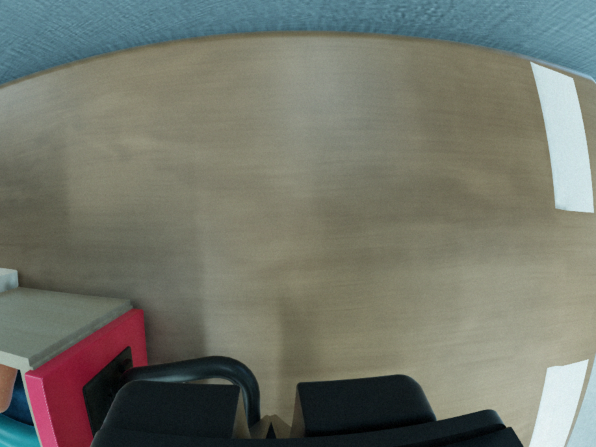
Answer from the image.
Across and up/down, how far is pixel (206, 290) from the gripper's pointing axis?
3.2cm left and 4.9cm up
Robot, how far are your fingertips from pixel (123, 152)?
15.3cm
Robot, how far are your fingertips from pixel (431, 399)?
9.5cm
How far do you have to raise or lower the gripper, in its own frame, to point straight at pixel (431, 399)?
1.2cm down
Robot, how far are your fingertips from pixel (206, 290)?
7.2cm
